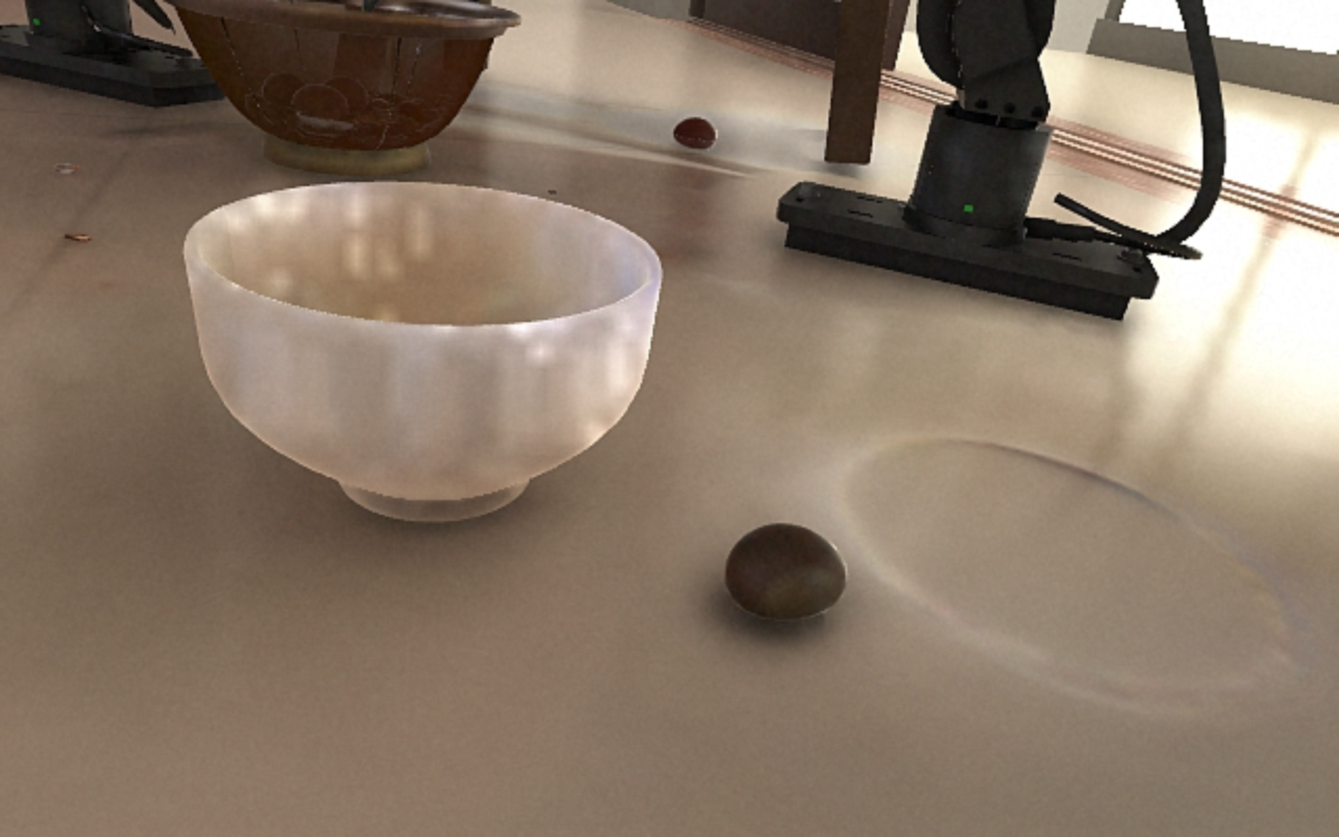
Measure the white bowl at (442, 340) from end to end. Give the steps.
True size ≈ 9.9 cm
Edges: (200, 351), (648, 351)
Size in pixels = 648 - 200 = 448 px
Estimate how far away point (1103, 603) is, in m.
0.238
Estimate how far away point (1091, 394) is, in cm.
36.7
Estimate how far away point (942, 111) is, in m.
0.460
